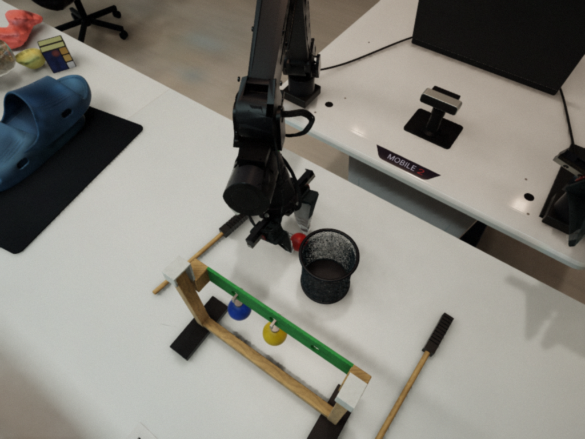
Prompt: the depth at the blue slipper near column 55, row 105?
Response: Depth: 0.771 meters.

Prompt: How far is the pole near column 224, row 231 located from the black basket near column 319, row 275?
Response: Straight line: 0.189 meters.

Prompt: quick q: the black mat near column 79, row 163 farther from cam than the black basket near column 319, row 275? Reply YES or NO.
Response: YES

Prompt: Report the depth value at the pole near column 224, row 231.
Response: I'd estimate 0.693 meters.

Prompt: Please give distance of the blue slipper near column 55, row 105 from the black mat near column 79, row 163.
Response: Looks like 0.121 meters.

